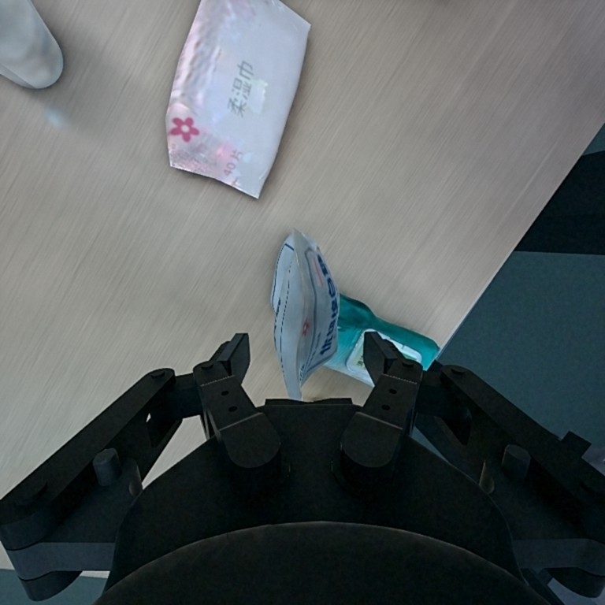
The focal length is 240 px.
Q: Can you tell how far the spot at column 146, row 305 is from the camera? Use inches.
A: 11.1
Q: Can you tell how far the spot at column 52, row 80 is from the camera? Use inches.
A: 8.4
Q: Can you tell how far the spot at column 12, row 254 is from the camera? Use inches.
A: 9.5
Q: Can you tell how far the spot at column 356, row 365 is from the camera? Use inches.
A: 12.2
